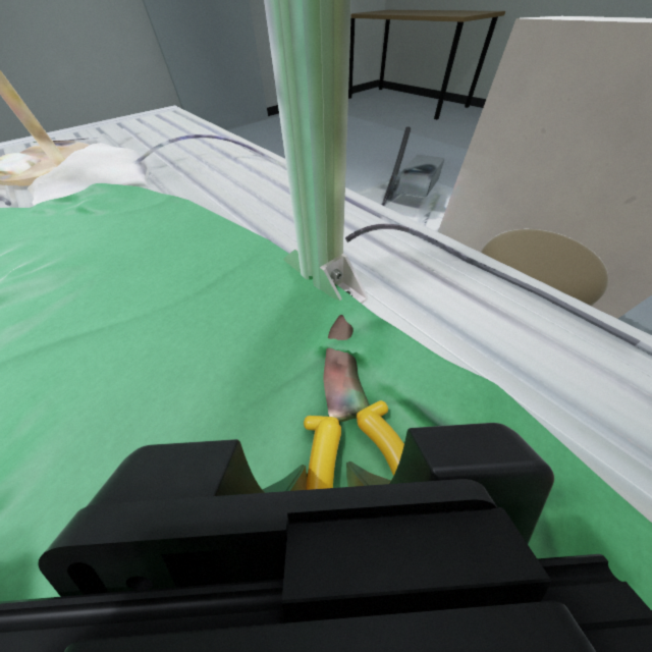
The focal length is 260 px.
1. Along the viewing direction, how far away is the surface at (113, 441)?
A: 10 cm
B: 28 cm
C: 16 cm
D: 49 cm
C
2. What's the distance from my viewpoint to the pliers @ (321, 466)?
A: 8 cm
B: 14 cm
B
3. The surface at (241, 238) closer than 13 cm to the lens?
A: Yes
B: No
B
